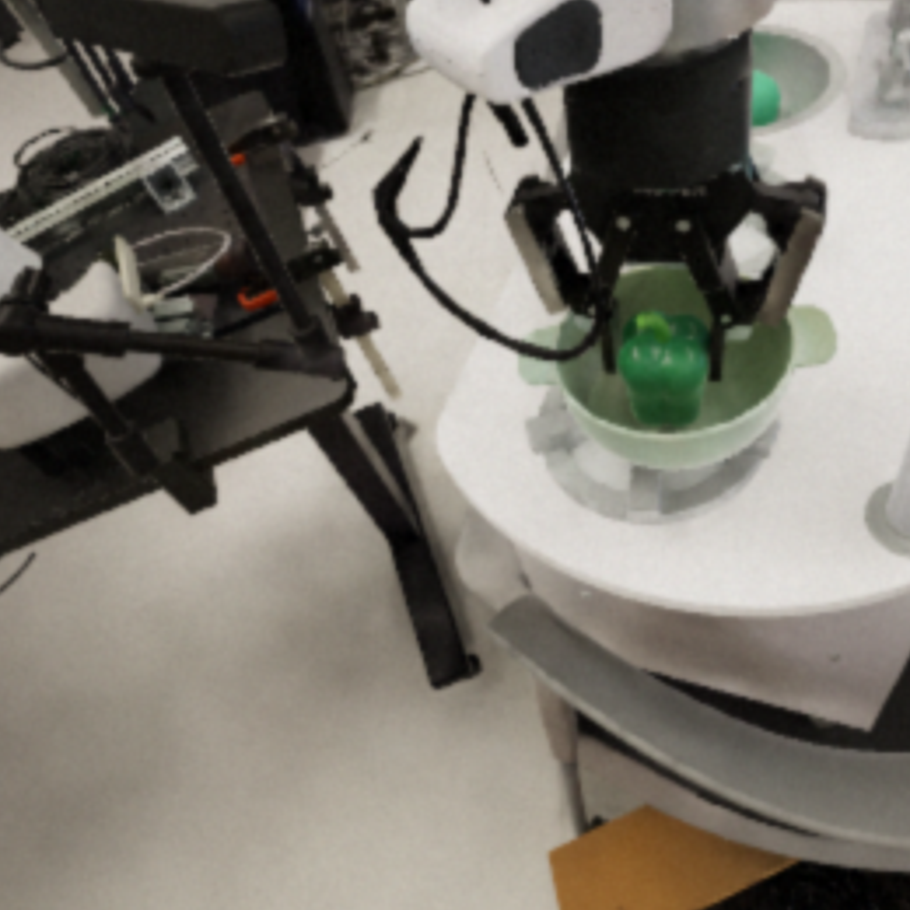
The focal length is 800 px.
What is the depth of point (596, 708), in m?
0.468
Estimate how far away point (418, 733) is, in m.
1.283
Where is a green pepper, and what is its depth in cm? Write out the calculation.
Location: (659, 369)
Edge pixels: (620, 369), (706, 369)
Size in pixels = 706 - 620 = 86 px
Real size ≈ 4.1 cm
Distance = focal length * real size / size in pixels = 800 * 4.1 / 86 = 38.1 cm
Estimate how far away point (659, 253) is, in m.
0.362
